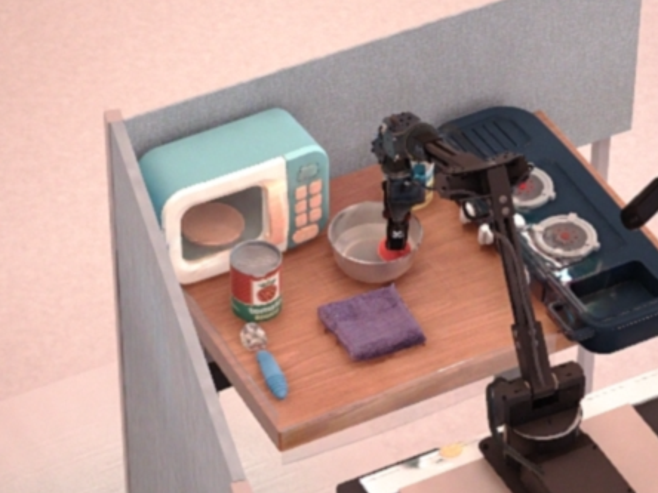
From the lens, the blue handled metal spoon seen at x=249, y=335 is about 13 ft away.
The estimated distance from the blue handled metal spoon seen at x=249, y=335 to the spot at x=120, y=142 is 1 ft.
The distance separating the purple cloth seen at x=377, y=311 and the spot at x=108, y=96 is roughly 5 ft.
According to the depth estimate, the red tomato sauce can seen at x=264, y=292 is 13 ft from the camera.
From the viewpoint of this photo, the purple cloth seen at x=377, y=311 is 14 ft away.
